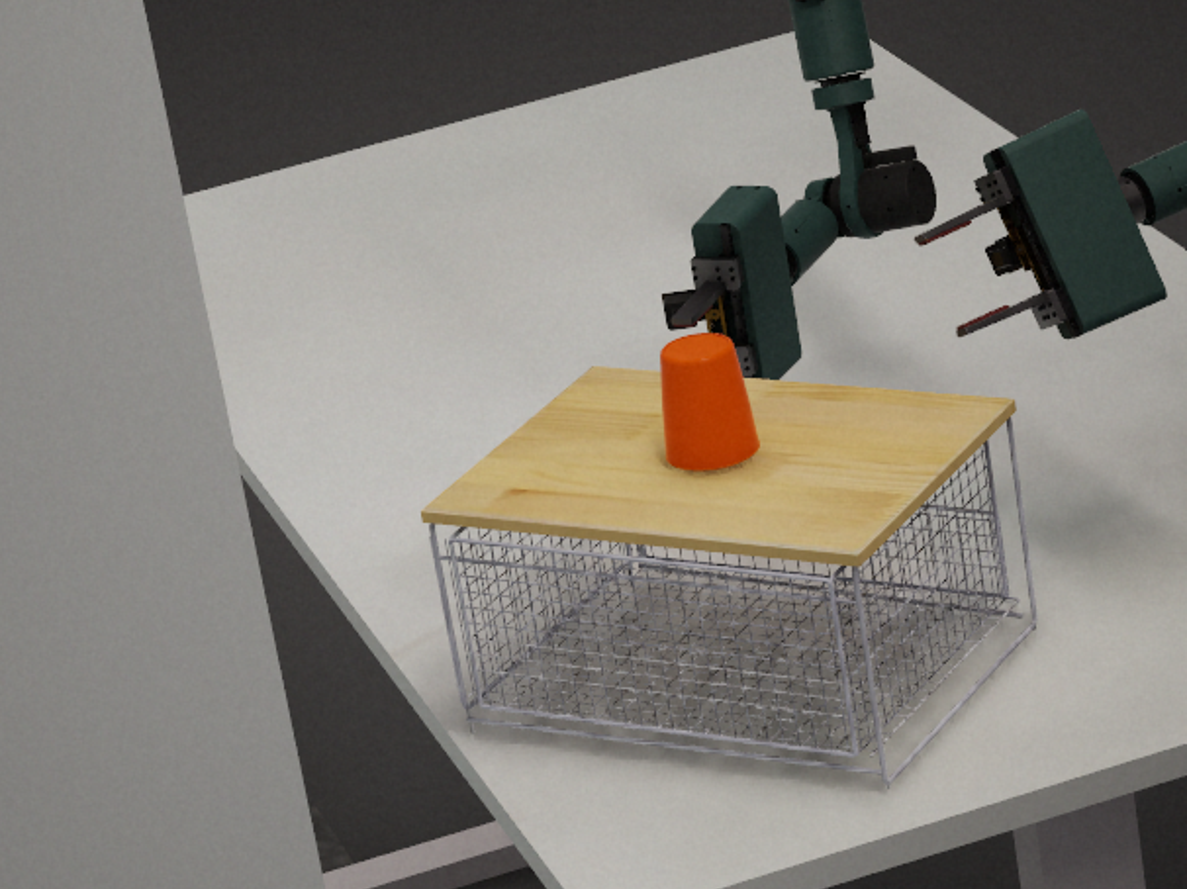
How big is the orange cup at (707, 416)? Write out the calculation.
True span ≈ 10.2 cm
Edges: (696, 332), (715, 469)
Span in pixels = √((715 − 696)² + (469 − 332)²) = 138 px
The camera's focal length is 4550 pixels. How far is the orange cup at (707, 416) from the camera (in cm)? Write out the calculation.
Depth = focal length × true span / span in pixels = 4550 × 10.2 / 138 = 336.3 cm
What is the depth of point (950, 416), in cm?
334.2
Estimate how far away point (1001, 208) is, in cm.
339.1
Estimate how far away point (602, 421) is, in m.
3.441
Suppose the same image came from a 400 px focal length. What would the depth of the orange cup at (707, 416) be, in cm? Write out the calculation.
Depth = focal length × true span / span in pixels = 400 × 10.2 / 138 = 29.6 cm
